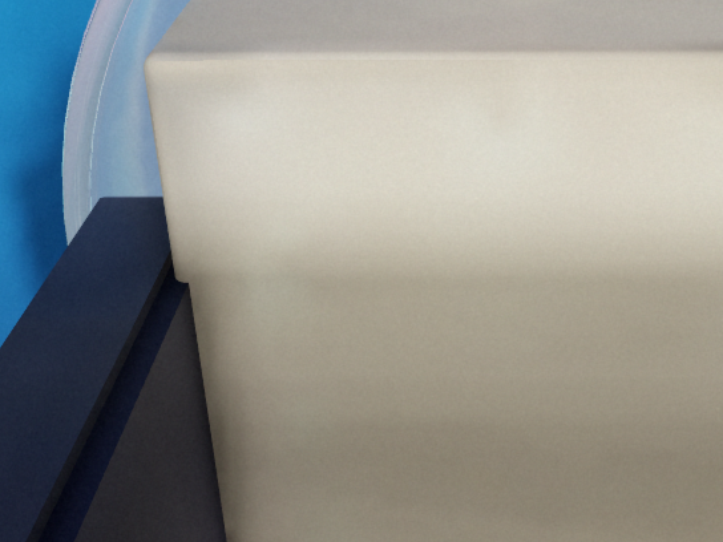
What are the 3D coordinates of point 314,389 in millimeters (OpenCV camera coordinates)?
(-2, 6, 62)

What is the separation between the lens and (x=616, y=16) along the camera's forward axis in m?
0.057

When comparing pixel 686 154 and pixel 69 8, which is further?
pixel 69 8

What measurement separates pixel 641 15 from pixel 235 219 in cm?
2.3

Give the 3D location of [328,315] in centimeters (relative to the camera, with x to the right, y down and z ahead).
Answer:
(-0.2, 0.2, 6.0)

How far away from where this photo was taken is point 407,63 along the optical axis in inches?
2.07

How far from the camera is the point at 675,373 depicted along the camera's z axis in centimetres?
6.0

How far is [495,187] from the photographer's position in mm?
55

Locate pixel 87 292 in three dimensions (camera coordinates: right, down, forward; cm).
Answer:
(-1.3, 0.1, 5.8)

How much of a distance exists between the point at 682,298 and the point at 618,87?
0.012 m

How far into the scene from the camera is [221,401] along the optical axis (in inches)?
2.48

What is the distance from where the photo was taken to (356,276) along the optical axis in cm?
5.8

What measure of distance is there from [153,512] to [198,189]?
0.015 metres

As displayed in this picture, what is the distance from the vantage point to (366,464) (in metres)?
0.064

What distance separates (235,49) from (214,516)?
0.026 meters

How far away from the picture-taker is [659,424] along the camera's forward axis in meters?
0.062

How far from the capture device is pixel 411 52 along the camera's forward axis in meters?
0.053

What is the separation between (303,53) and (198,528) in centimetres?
2.6

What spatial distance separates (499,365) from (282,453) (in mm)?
13

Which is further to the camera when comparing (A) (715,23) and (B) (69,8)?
(B) (69,8)
